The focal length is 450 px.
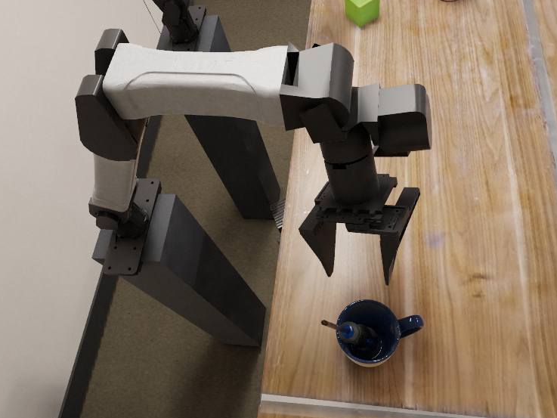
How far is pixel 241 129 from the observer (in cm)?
131.4

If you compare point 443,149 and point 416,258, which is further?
point 443,149

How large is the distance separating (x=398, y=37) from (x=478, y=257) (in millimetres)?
512

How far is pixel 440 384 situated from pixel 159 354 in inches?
49.02

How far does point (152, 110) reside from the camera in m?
0.473

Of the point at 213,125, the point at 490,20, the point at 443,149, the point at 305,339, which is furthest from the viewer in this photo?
the point at 213,125

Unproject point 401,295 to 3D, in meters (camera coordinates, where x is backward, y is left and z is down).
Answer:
(-0.719, -0.197, 0.138)

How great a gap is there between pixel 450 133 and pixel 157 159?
1521 millimetres

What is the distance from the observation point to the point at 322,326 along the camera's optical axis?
2.360 ft

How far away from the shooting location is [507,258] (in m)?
0.716

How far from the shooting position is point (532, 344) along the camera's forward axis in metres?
0.655

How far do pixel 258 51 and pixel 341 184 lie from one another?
171 mm

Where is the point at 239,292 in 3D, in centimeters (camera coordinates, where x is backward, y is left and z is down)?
(-132.5, 11.6, 24.5)

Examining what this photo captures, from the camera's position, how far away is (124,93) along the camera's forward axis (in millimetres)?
446

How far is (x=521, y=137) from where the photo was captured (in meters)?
0.806

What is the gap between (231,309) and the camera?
4.122 ft
